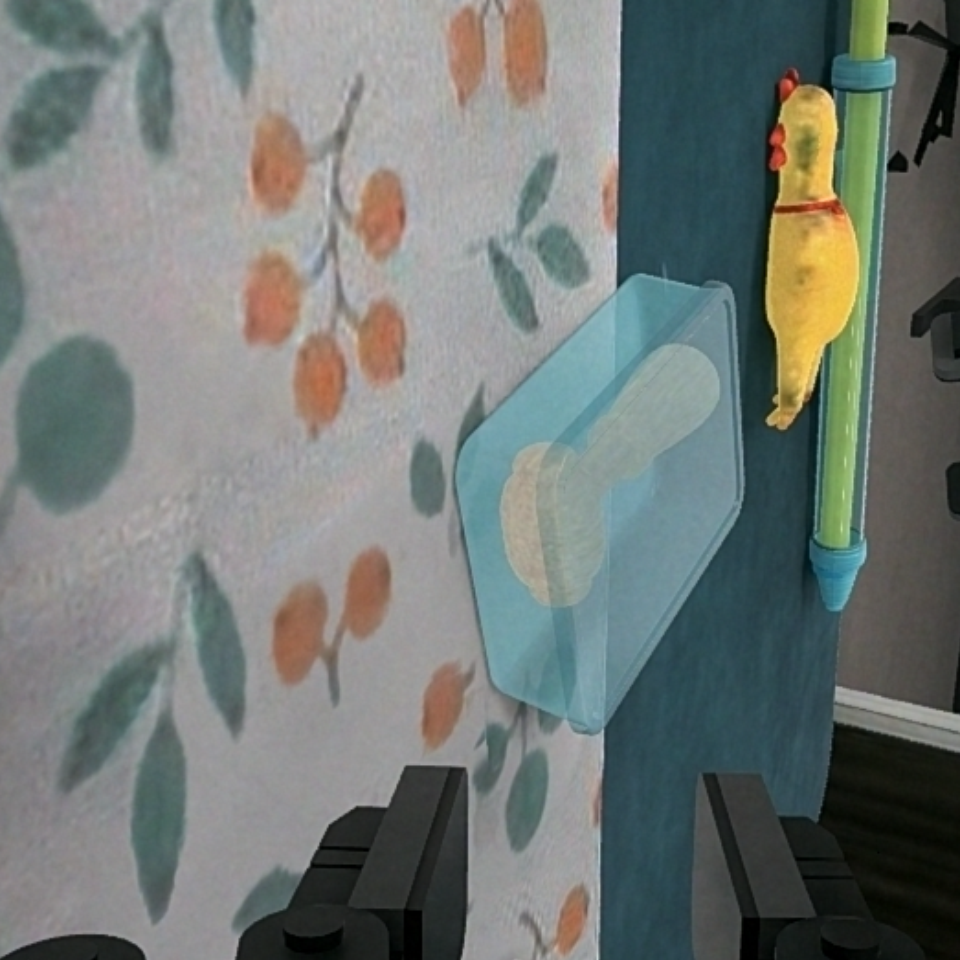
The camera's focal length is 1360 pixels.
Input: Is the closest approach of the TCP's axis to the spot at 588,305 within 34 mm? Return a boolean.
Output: false
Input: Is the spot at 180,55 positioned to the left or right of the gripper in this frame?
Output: left
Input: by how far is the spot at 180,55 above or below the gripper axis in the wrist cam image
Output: up 105 mm
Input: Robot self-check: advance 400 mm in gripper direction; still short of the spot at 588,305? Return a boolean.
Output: false
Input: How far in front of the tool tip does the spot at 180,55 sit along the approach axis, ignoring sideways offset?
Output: 142 mm
